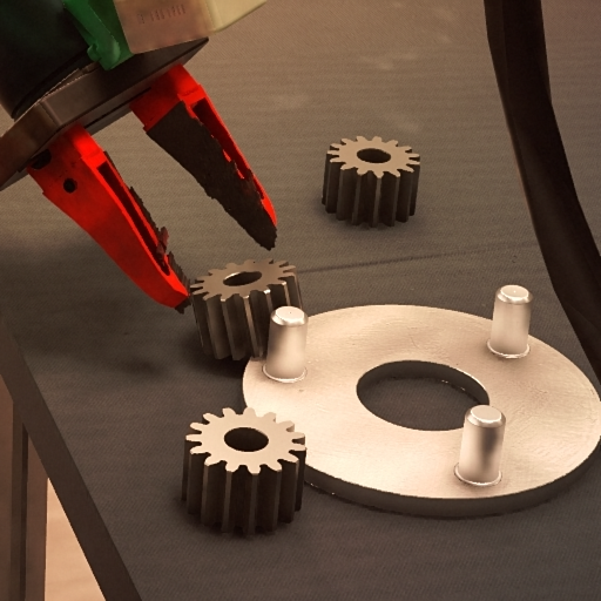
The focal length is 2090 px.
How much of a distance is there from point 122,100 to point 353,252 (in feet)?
0.465

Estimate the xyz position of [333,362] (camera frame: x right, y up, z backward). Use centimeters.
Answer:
(1.3, -2.4, -80.7)

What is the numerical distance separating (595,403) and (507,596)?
0.402 ft

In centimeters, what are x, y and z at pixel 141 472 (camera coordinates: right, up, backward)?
(-5.7, -6.1, -74.5)

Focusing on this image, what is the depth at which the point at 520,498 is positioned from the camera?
0.741m

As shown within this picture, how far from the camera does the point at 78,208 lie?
78.9 cm

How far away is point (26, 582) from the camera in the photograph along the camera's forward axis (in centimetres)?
146.0

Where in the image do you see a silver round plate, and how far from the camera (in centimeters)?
(402, 468), 74.6 centimeters

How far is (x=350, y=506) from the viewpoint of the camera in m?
0.737

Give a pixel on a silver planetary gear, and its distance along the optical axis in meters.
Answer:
(256,465), 0.709 meters

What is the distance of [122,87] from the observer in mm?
793

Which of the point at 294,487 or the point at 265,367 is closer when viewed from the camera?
the point at 294,487

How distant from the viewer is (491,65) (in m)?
1.103

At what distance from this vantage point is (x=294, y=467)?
714mm

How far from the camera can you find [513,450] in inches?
30.04

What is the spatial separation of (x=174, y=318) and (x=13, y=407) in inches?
22.71

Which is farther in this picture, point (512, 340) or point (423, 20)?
point (423, 20)

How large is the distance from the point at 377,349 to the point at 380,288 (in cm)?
6.5

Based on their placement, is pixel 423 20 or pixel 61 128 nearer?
pixel 61 128
